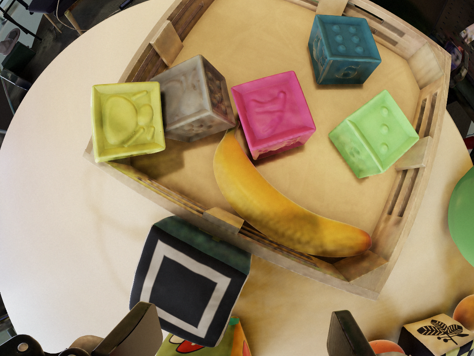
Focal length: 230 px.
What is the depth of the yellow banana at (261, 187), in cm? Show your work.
True size: about 14.4 cm
Opposite edges: (216, 148), (341, 257)
Size in pixels = sqrt((341 - 216)^2 + (257 - 148)^2) = 166 px
Distance = focal length * true size / size in pixels = 230 * 14.4 / 166 = 20.0 cm
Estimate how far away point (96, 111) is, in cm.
12.4
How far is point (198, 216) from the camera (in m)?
0.169
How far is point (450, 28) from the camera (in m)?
0.261
